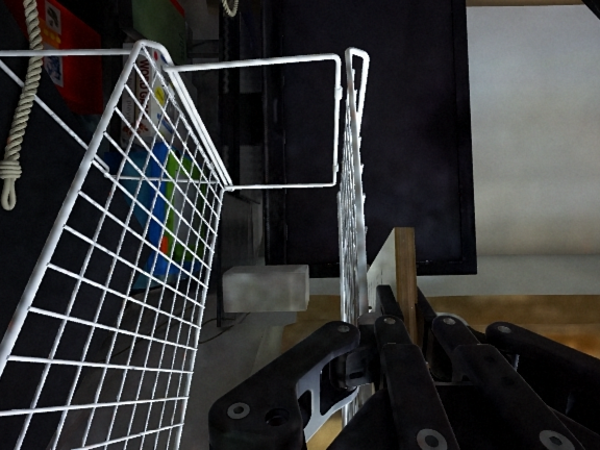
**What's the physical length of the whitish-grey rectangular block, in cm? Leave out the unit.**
20.9

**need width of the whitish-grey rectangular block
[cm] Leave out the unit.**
11.5

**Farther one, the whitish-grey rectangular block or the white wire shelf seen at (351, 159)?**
whitish-grey rectangular block

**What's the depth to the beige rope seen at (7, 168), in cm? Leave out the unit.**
34.1

